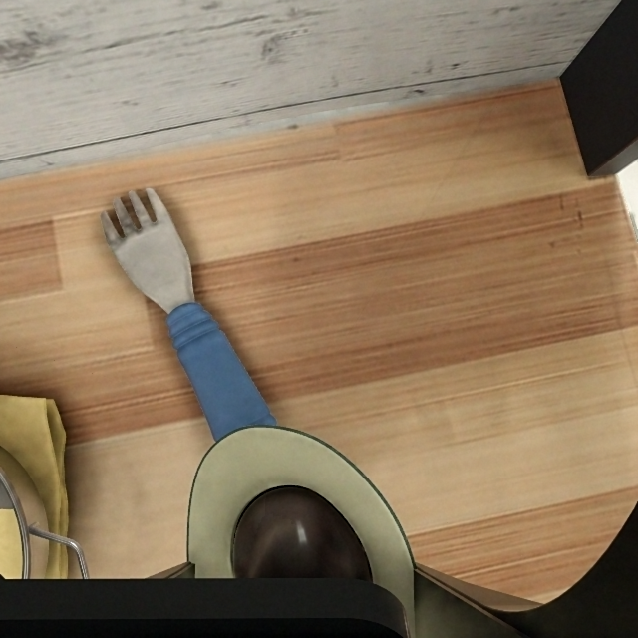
Where along the depth axis is point (292, 341), counting from the camera?
(A) 22.2 centimeters
(B) 7.2 centimeters
(C) 39.1 centimeters
(D) 12.6 centimeters
A
hey which is further back, point (267, 561) or the silver pot at (32, 542)
(A) point (267, 561)
(B) the silver pot at (32, 542)
B
The blue-handled utensil at (216, 386) closer than 10 centimeters to the lens?
(A) Yes
(B) No
B
How much distance separates the camera from point (108, 498)?
(A) 21.2 centimeters
(B) 10.6 centimeters
A
How long would a straight line from the silver pot at (32, 542) to the blue-handled utensil at (216, 386) be?
(A) 7.9 centimeters
(B) 14.6 centimeters
(C) 27.1 centimeters
(D) 4.3 centimeters
A
Point (473, 380) and point (289, 343): distance?
(A) 2.6 centimeters
(B) 7.5 centimeters
(C) 4.4 centimeters
B
